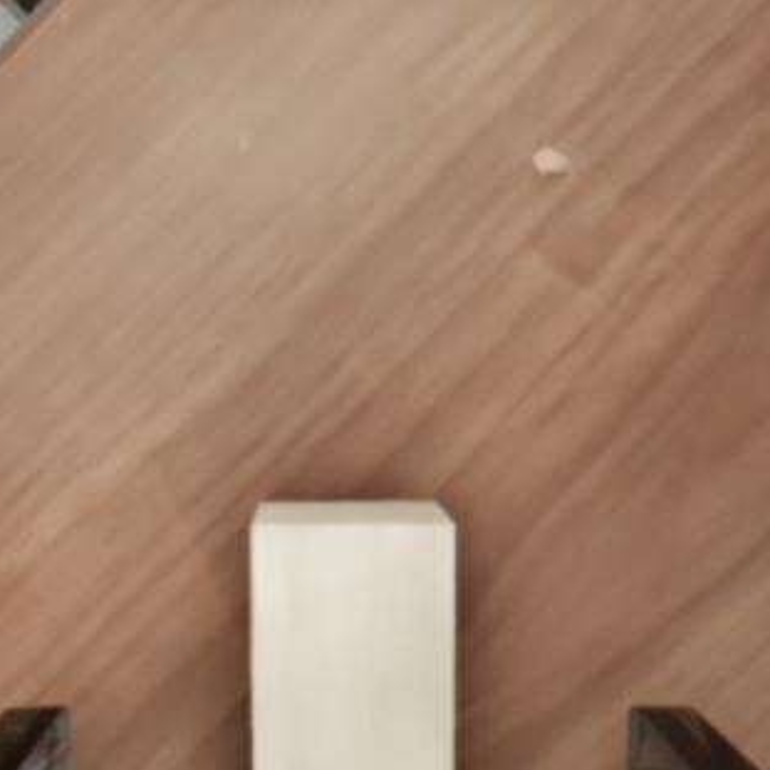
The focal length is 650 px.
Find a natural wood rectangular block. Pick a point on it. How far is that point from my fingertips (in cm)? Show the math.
Where the fingertips would meet: at (342, 746), depth ≈ 8.5 cm
Natural wood rectangular block: at (315, 682), depth ≈ 9.1 cm
Forward = object depth - fingertip depth = 9.1 - 8.5 = 0.6 cm
Right of the fingertips ≈ -0.4 cm
Down from the fingertips ≈ -0.6 cm
Distance = √(forward² + right² + down²) = √(0.6² + (-0.4)² + (-0.6)²) = 0.9 cm
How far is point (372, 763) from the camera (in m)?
0.091
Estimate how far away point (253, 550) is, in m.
0.090
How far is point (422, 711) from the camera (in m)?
0.091
